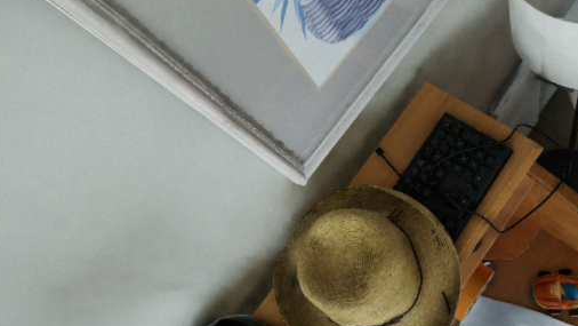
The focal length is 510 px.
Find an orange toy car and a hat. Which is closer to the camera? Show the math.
Orange toy car: at (566, 292), depth ≈ 107.9 cm
Hat: at (335, 232), depth ≈ 74.9 cm
Comparison: 74.9 < 107.9
Closer: hat
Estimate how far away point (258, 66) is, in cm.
60.8
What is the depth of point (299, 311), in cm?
81.1
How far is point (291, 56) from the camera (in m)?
0.646
